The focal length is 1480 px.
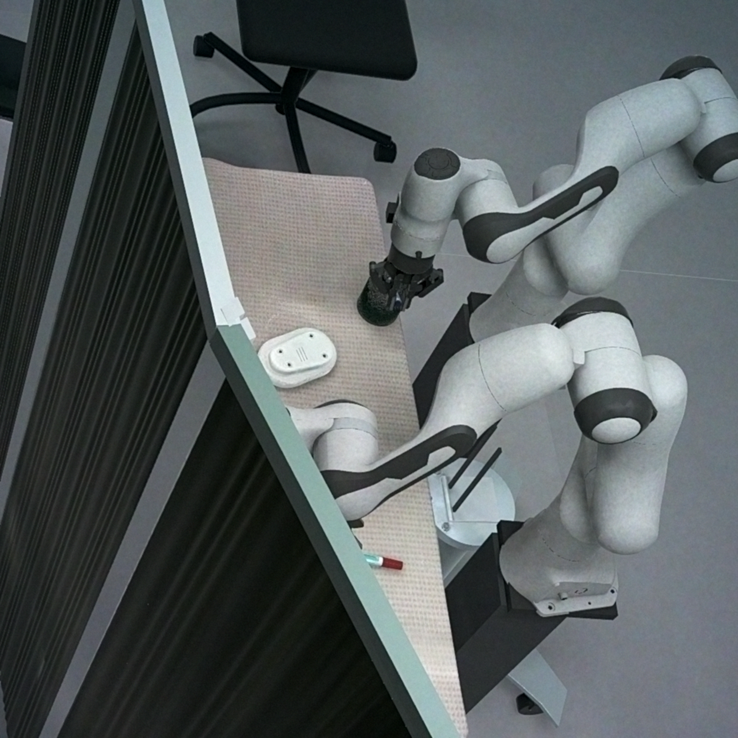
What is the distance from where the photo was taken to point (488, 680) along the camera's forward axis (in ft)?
9.439

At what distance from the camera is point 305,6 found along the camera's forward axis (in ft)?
11.756

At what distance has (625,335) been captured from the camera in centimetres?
205.9

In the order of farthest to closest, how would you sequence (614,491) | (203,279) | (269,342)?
(269,342) > (614,491) > (203,279)

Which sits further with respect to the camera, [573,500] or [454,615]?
[454,615]

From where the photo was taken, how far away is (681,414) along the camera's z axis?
2135 millimetres

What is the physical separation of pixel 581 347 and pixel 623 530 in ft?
1.183

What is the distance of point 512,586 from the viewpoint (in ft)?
8.433

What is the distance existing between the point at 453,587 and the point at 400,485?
2.466 feet

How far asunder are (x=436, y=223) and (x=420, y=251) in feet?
0.214

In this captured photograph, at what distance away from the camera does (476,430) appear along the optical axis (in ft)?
6.756

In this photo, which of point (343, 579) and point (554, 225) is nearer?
point (343, 579)

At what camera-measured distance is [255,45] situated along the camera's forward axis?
11.387ft

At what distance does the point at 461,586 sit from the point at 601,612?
284 mm

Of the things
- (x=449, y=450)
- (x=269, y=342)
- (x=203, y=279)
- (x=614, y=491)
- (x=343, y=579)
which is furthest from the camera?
(x=269, y=342)

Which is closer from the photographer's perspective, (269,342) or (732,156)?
(732,156)

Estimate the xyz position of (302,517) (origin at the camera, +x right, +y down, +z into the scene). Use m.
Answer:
(-0.060, 0.134, 1.332)

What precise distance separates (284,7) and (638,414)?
189.6 centimetres

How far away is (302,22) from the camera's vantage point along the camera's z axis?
11.640ft

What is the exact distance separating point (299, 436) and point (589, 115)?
115.6 cm

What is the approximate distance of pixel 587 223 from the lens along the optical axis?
100.04 inches

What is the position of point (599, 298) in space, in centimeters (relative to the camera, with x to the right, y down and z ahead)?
(32.7, -9.9, 209.3)

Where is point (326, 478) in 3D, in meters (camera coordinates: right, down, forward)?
(-0.060, 0.155, 2.095)
